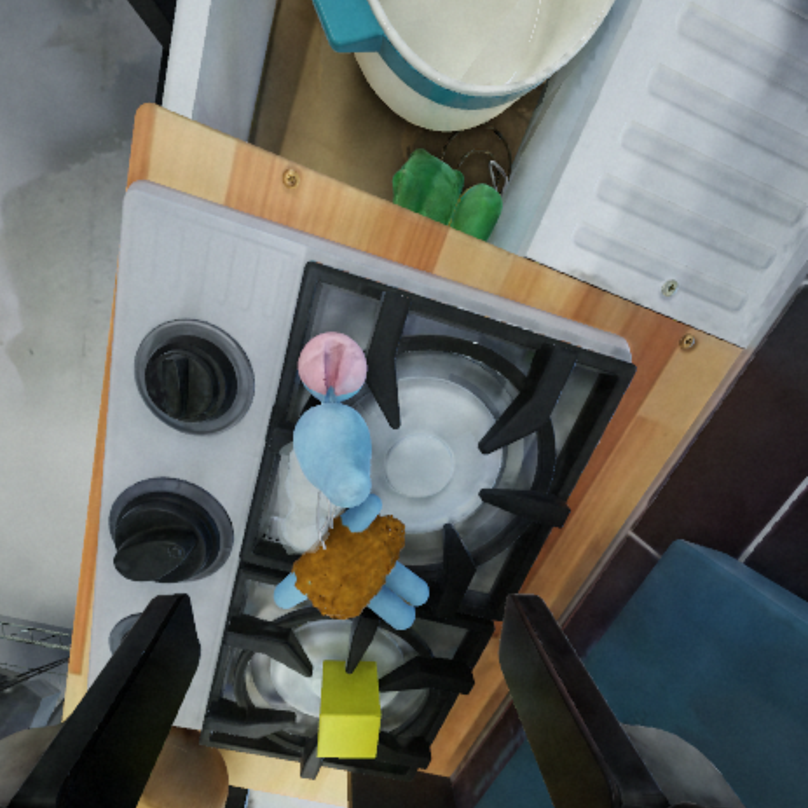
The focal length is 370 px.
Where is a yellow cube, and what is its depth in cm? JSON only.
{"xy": [339, 712], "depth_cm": 17.3}
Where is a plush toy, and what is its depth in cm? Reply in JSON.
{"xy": [341, 575], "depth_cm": 13.6}
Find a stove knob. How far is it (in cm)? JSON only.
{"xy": [164, 536], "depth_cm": 16.0}
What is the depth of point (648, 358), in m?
0.172
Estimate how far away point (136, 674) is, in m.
0.064
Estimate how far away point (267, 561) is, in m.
0.173
